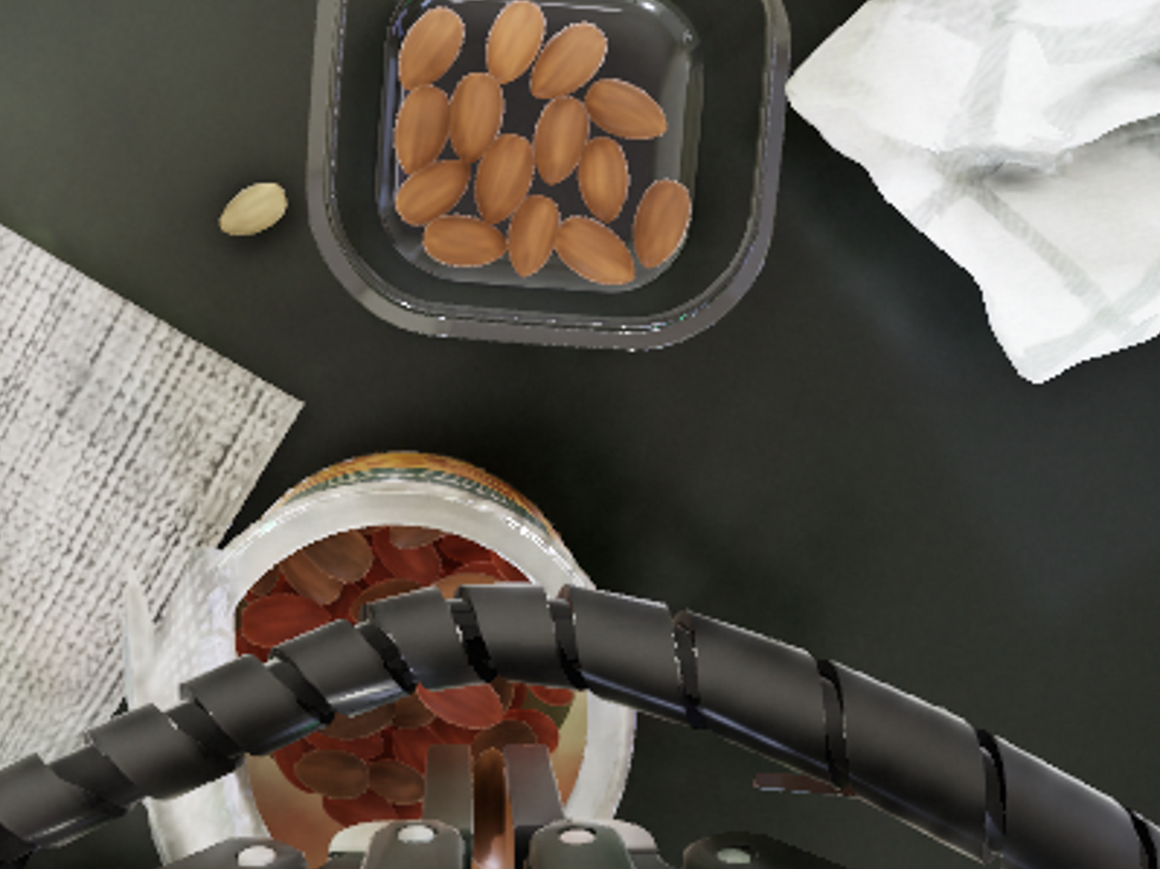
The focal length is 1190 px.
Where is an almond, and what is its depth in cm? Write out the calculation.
Location: (600, 175)
Edges: (603, 137), (603, 220)
Apparent span = 220 − 137 = 83 px
Physical span ≈ 1.8 cm
Distance from the camera = focal length × physical span / apparent span = 1190 × 1.8 / 83 = 25.8 cm
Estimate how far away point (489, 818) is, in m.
0.185
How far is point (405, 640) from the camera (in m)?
0.119
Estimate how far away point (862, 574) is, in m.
0.275
